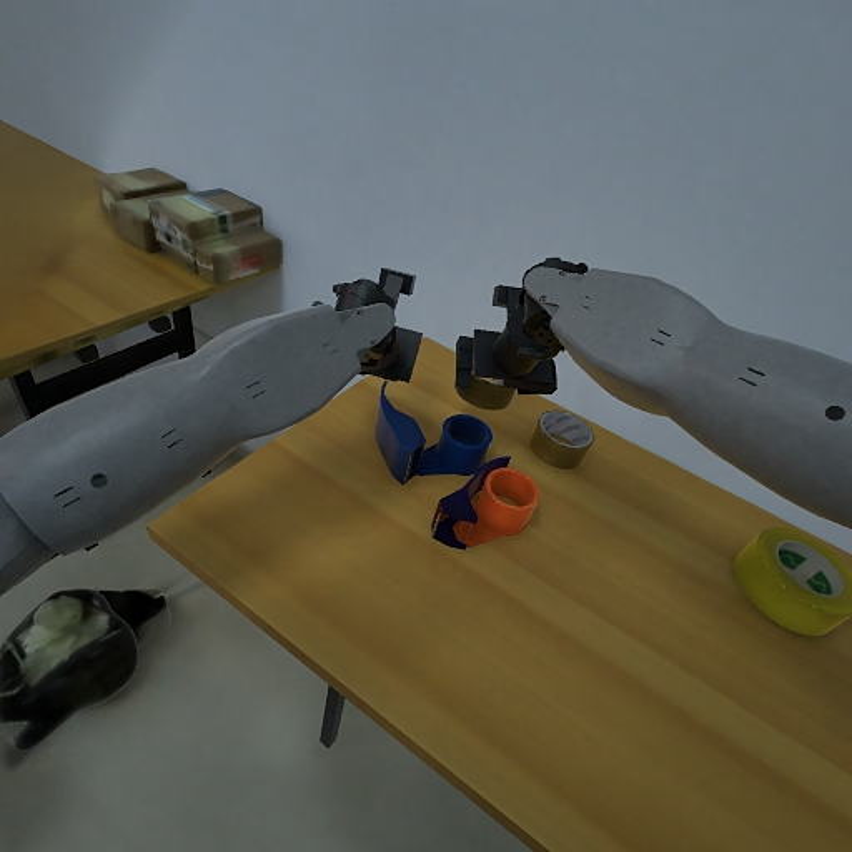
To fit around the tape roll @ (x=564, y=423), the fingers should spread 9 cm.
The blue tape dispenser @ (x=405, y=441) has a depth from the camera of 66 cm.
